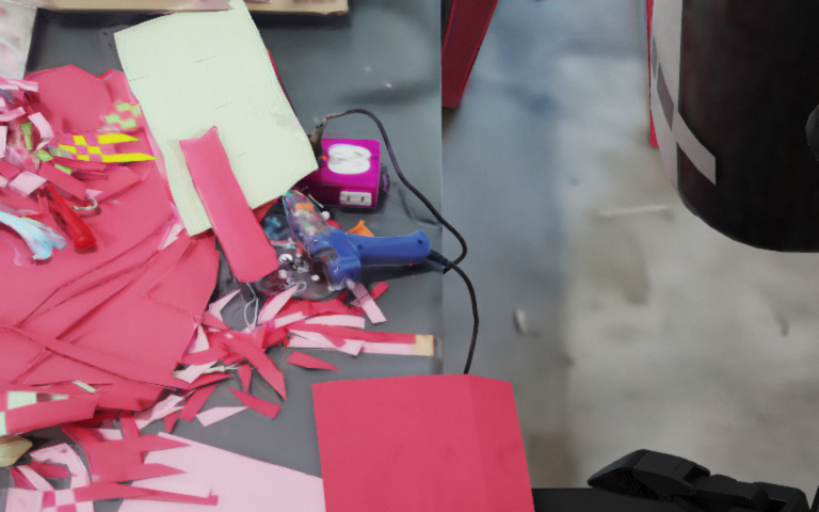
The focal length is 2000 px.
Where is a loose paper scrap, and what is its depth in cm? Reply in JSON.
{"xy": [357, 319], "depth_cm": 170.0}
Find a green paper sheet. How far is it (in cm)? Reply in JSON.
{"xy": [173, 111], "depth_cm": 186.1}
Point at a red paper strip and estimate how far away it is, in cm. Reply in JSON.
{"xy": [221, 189], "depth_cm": 176.7}
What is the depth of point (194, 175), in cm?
178.8
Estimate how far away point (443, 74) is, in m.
2.976
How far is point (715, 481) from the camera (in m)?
1.456
